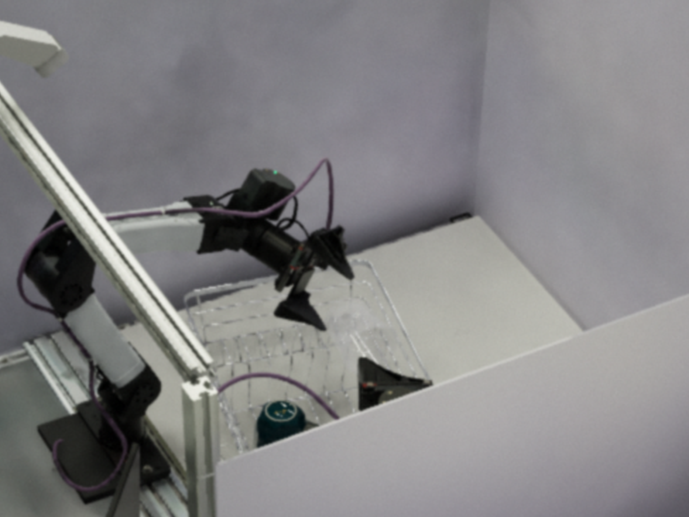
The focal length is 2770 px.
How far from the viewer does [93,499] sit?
13.423 feet

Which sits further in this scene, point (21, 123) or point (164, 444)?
point (164, 444)

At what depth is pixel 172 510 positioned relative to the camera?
408.2 cm

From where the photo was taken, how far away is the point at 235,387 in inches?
169.44

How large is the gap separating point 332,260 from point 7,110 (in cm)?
78.9

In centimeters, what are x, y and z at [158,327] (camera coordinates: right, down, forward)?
(-20.0, 7.4, 298.4)

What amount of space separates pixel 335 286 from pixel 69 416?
0.474 metres

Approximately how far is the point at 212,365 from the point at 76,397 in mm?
1369

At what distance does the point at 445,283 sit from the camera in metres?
4.512

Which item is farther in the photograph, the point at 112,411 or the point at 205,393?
the point at 112,411

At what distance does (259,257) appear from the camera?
159.81 inches

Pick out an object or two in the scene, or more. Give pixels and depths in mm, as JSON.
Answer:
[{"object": "clear cup", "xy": [355, 338], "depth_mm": 3895}]

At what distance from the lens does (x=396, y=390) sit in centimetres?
378.6

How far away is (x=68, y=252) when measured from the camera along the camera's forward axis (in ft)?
12.720

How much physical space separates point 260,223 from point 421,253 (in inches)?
22.56

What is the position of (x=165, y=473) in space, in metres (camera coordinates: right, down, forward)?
(-0.266, 0.321, 4.119)

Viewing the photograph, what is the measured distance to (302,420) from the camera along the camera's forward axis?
13.317 feet
